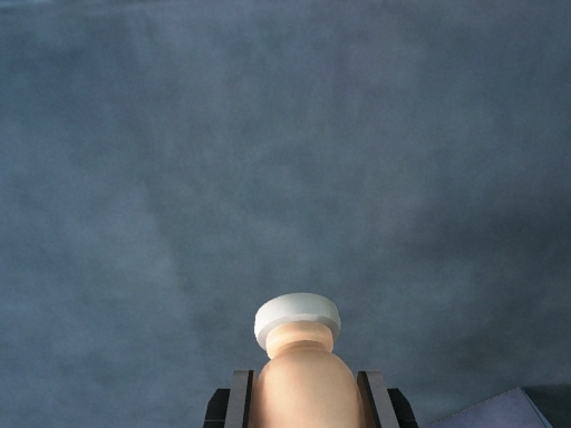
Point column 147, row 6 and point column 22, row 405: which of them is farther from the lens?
point column 22, row 405
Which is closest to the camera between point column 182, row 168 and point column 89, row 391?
point column 182, row 168
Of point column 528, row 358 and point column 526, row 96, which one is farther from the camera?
point column 528, row 358
